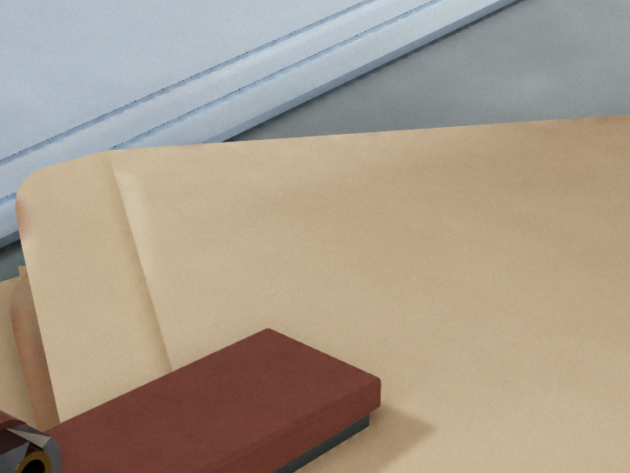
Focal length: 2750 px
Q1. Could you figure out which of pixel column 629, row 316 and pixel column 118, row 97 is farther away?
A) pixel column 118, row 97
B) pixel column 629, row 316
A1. A

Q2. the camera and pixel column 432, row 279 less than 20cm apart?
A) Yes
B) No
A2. B

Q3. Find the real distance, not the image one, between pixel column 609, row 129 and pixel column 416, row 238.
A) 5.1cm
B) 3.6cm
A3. A

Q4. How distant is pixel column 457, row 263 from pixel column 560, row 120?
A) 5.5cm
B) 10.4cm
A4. A

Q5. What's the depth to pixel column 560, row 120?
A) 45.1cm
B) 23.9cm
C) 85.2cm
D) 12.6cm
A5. A

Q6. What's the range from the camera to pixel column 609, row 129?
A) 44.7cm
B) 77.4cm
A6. A

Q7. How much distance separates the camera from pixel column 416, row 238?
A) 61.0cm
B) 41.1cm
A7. B

